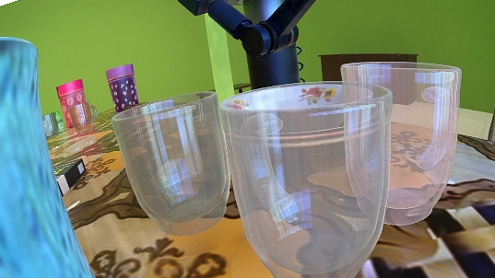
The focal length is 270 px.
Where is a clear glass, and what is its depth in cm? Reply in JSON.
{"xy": [295, 162], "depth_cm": 8.8}
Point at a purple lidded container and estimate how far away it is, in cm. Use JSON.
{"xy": [118, 88], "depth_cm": 96.4}
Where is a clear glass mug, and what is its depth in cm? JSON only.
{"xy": [170, 165], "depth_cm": 15.1}
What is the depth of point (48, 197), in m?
0.070
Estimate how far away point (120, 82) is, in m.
0.957
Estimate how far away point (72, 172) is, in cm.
30.7
